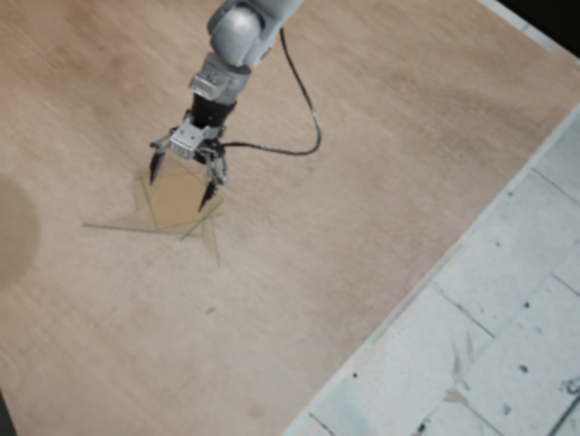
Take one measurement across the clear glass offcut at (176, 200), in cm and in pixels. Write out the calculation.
Real span ≈ 9.2 cm
Opposite edges: (160, 186), (201, 221)
Apparent span = sqrt((201 - 160)^2 + (221 - 186)^2) = 54 px
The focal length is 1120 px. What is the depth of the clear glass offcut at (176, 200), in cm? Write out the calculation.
Distance = focal length * real span / apparent span = 1120 * 9.2 / 54 = 190.8 cm
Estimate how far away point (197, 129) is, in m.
1.723
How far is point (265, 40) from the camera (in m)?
1.663
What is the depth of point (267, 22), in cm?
164.7
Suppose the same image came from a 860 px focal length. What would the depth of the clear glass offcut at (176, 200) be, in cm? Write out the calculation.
Distance = focal length * real span / apparent span = 860 * 9.2 / 54 = 146.5 cm
